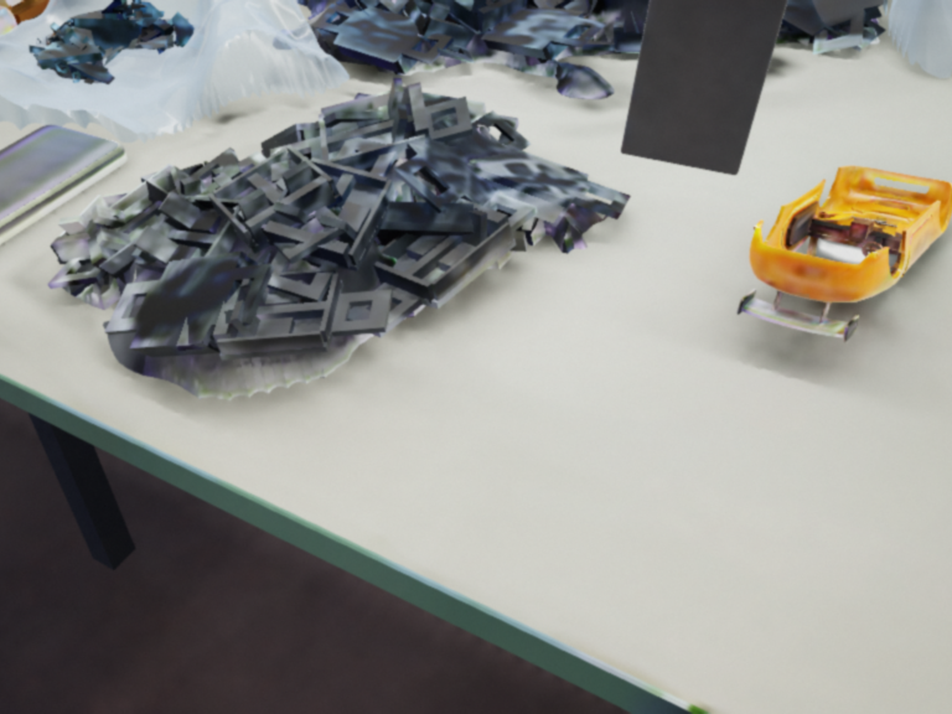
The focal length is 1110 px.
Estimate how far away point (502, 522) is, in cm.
40.3
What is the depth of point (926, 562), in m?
0.361
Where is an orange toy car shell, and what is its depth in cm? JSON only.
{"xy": [877, 220], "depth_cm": 50.6}
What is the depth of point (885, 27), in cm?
67.5
